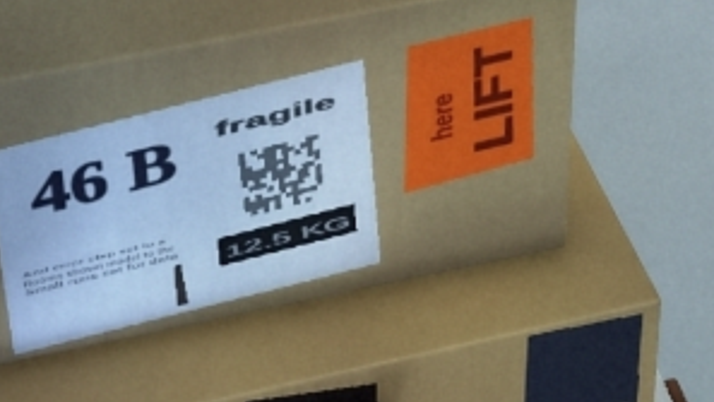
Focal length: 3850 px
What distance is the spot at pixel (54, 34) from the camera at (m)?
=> 1.52
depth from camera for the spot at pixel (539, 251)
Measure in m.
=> 1.65
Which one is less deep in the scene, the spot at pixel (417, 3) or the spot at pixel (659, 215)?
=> spot at pixel (417, 3)
